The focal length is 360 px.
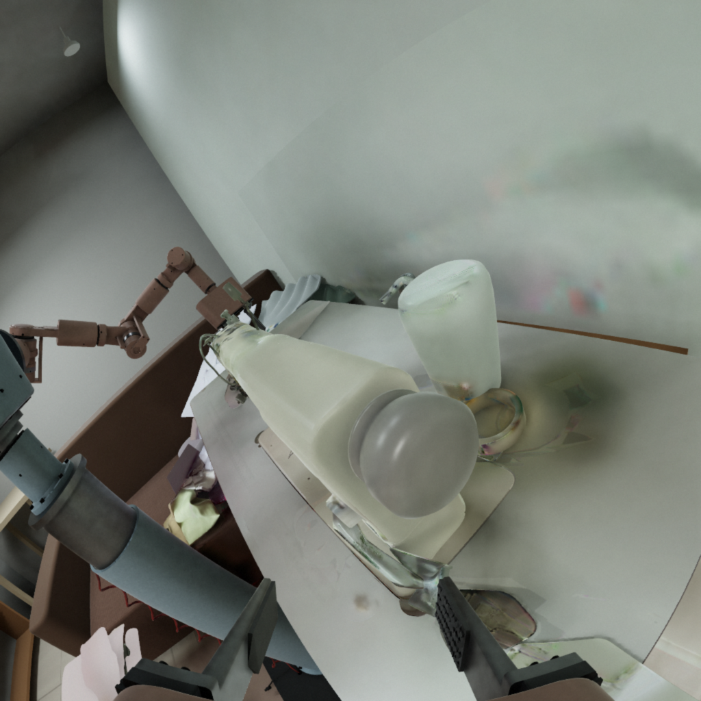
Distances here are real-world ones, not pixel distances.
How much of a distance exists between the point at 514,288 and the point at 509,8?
602mm

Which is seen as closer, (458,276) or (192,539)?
(458,276)

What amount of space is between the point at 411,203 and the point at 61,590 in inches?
80.86

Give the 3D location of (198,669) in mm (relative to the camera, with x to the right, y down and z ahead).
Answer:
(-624, 1310, 972)

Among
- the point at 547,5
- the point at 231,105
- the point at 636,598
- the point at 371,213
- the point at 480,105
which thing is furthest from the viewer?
the point at 231,105

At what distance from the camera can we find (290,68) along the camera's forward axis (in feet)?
2.465

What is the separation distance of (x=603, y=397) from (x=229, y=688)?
1.459 ft

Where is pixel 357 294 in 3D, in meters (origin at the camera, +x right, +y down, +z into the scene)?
(0.026, -0.223, 1.425)

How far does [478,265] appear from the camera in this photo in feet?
1.295

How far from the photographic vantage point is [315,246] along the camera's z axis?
1402 millimetres

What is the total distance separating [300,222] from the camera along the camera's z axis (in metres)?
1.344

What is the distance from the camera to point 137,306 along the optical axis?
0.963 metres

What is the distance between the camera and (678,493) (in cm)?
21.8

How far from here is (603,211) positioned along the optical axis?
48.1cm

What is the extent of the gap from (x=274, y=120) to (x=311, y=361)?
1.027 meters

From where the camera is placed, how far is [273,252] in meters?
1.789

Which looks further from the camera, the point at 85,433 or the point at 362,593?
the point at 85,433
